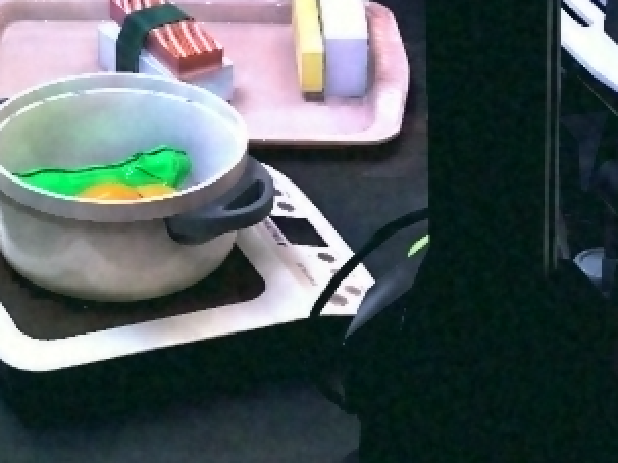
(1) depth from camera for the point at (439, 33)
Measure in m. Answer in a sentence.
Solution: The point at (439, 33) appears at a camera distance of 1.11 m.
(2) Tell me the distance from the viewpoint to the point at (610, 5). Measure in m. Answer in a sentence.
Solution: The camera is separated from the point at (610, 5) by 1.42 m.
(3) I'm checking: the white pot near (64, 129) further than 0.78 m from the camera? Answer yes or no.
Solution: yes
(4) Tell me how far into the scene the point at (586, 86) sits, measured from the camera. Measure in m. Answer in a sentence.
Solution: The point at (586, 86) is at a depth of 1.45 m.
